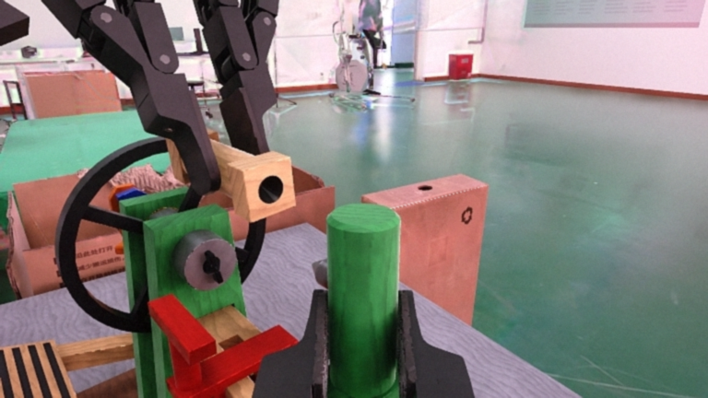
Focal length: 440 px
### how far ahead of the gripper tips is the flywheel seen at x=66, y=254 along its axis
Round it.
The flywheel seen at x=66, y=254 is 6 centimeters ahead.

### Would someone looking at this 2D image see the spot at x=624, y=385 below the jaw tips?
Yes.

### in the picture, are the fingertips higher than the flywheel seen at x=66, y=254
No.

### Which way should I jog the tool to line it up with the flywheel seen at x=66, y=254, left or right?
Left!

